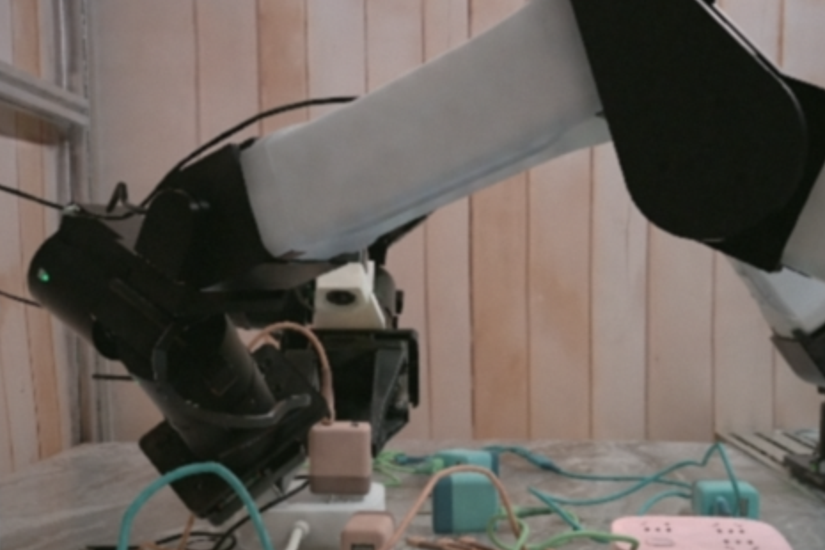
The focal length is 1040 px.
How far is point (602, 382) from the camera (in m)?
1.214
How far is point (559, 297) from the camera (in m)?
1.211
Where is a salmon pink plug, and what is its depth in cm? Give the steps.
Pixel: (341, 453)
Edge pixels: (309, 442), (370, 442)
Size in pixels = 370 - 309 = 61 px
Actual size ≈ 4.1 cm
Distance = focal length · actual size / size in pixels = 1040 · 4.1 / 61 = 69.9 cm
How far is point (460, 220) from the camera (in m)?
1.207
